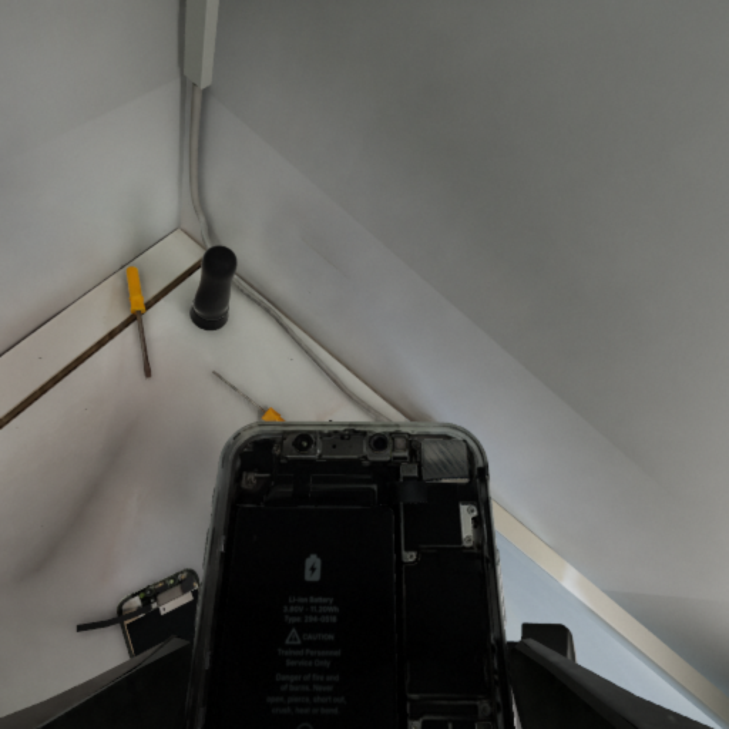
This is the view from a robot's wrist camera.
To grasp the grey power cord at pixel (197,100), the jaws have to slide left.
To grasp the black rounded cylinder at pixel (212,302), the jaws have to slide left.
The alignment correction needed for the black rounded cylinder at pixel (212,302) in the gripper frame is 161 millimeters to the left and 30 millimeters down.
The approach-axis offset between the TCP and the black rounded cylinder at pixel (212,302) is 407 millimeters.
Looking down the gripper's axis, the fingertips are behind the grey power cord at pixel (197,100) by 390 millimeters.
